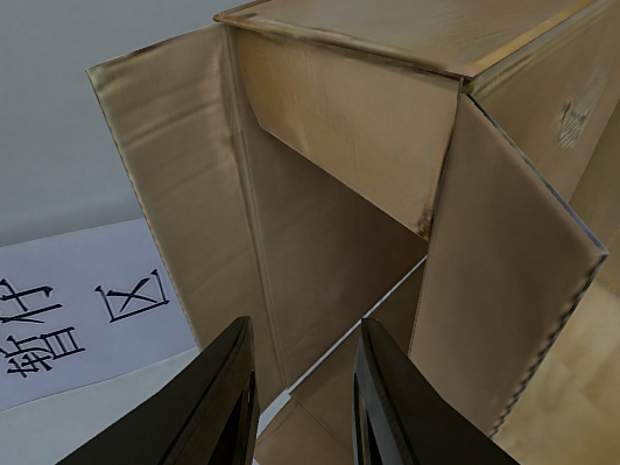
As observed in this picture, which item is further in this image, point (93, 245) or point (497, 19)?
point (93, 245)

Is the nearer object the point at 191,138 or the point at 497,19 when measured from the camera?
the point at 497,19

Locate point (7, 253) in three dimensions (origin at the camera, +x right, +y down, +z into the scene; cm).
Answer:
(-23.1, 1.6, 31.5)

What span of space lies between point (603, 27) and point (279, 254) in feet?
0.719

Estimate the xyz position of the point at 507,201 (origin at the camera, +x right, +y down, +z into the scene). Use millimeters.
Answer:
(46, -7, 94)

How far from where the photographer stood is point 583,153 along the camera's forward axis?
31.4 centimetres

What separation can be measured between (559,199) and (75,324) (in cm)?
43.5

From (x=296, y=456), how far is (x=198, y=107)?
0.323m

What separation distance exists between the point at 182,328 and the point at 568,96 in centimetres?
42.7

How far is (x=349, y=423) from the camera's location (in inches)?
15.53

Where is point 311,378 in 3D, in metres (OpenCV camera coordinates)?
(0.002, 0.150, 0.428)

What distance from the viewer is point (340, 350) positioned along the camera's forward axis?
449mm

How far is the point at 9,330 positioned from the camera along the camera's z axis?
371 millimetres

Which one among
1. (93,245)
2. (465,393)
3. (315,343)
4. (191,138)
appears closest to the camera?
(465,393)

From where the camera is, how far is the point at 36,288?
353 millimetres

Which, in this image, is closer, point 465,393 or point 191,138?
point 465,393

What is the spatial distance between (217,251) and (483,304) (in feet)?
0.542

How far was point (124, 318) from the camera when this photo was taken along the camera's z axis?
42.5 cm

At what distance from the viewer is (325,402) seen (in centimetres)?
40.9

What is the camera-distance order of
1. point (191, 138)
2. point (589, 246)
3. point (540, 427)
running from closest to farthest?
point (589, 246) → point (191, 138) → point (540, 427)

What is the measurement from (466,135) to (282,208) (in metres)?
0.170

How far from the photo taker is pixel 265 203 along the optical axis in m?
0.254

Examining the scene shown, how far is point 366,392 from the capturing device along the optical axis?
2.98 inches
